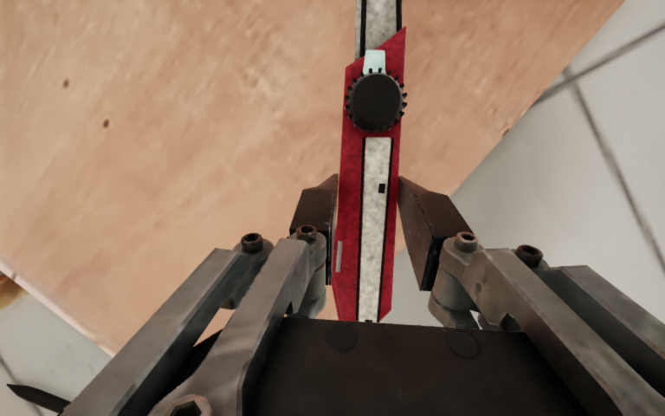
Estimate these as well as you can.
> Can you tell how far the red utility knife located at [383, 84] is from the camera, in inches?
~4.4 inches
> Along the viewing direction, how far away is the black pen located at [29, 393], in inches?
~8.8 inches
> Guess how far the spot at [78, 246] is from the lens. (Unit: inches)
~8.4 inches
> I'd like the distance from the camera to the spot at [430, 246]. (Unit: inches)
~3.1 inches
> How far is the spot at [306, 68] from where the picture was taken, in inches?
~7.5 inches
